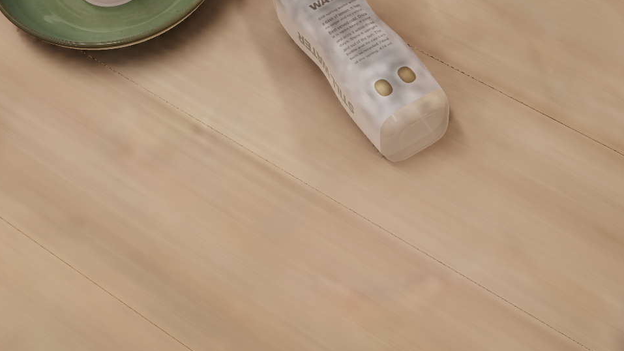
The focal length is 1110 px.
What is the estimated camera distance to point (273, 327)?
2.520ft

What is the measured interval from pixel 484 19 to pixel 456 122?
0.099 m

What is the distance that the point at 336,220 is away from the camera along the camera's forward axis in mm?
805

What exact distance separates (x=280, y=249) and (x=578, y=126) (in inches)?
9.44

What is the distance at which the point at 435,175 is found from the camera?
0.818 metres

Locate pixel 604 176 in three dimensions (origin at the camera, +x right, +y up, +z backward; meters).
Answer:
(0.211, -0.001, -0.807)

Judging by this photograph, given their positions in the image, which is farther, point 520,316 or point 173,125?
point 173,125

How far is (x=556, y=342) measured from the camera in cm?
74.8

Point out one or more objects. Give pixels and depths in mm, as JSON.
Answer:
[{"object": "white bottle", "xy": [390, 114], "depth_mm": 781}]

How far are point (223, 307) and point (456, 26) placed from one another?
294mm

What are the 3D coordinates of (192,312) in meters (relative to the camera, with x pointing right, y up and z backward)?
(-0.084, -0.096, -0.778)

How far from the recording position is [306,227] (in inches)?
31.68

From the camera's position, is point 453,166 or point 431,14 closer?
point 453,166

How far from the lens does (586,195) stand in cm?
80.1

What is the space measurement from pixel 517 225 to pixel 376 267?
10.5 centimetres

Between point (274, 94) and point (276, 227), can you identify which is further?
point (274, 94)

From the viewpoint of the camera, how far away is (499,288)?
77.1cm

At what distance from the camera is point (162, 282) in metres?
0.791
